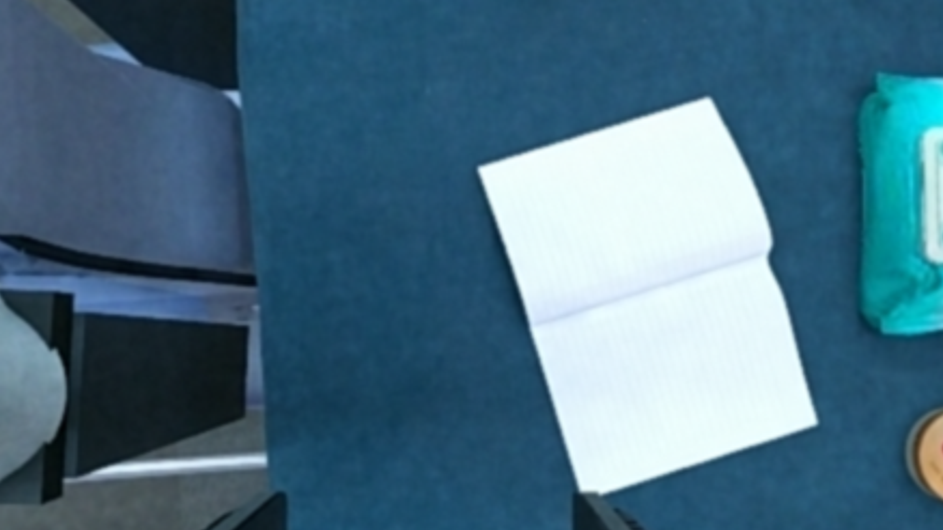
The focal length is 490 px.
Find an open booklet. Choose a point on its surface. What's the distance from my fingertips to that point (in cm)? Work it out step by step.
Where the fingertips would meet: pixel (430, 518), depth ≈ 15.3 cm
Open booklet: pixel (715, 371), depth ≈ 41.5 cm
Forward = object depth - fingertip depth = 41.5 - 15.3 = 26.2 cm
Right of the fingertips ≈ 22.5 cm
Down from the fingertips ≈ -2.2 cm
Total distance = √(forward² + right² + down²) = √(26.2² + 22.5² + (-2.2)²) = 34.6 cm
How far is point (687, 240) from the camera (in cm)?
40.4
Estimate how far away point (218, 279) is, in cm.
55.0
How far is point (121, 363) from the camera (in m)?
0.465
